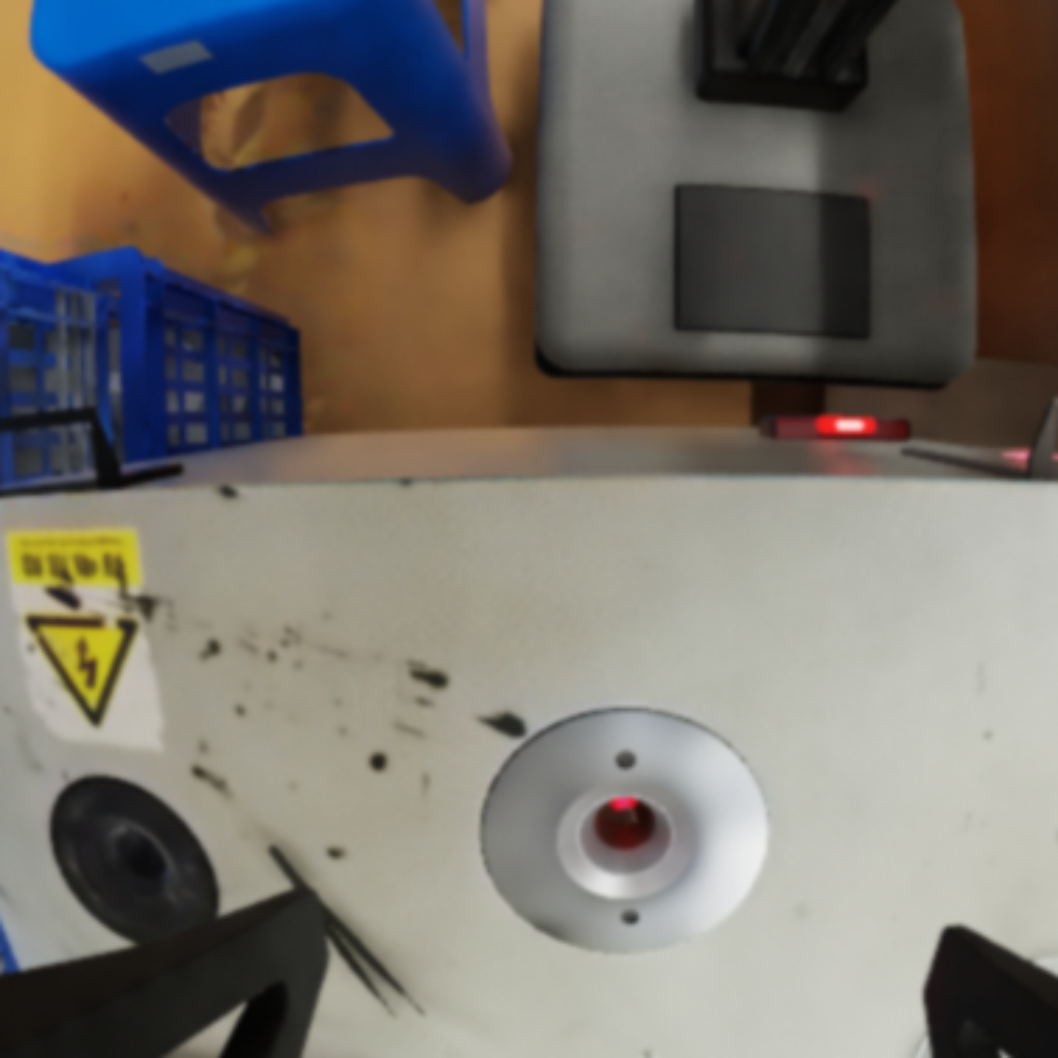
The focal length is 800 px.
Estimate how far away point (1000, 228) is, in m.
0.93
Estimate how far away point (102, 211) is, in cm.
88.6
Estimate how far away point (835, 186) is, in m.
0.73
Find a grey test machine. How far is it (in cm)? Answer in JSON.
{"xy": [281, 589], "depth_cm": 29.6}
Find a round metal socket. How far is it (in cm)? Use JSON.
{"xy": [661, 891], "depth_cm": 32.5}
